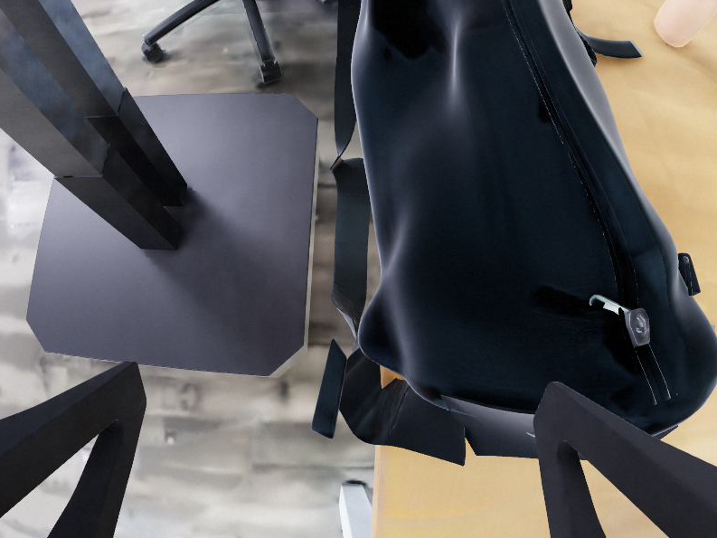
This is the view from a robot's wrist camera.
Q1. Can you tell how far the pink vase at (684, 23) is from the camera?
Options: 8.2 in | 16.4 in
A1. 16.4 in

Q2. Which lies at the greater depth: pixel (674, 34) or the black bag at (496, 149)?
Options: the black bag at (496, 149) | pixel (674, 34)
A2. pixel (674, 34)

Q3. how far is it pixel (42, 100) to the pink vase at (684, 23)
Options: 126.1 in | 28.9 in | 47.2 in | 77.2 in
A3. 28.9 in

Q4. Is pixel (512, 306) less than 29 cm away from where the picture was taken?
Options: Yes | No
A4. Yes

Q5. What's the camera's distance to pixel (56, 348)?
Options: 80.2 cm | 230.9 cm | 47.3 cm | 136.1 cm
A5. 80.2 cm

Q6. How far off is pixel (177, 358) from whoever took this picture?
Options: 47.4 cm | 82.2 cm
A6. 82.2 cm

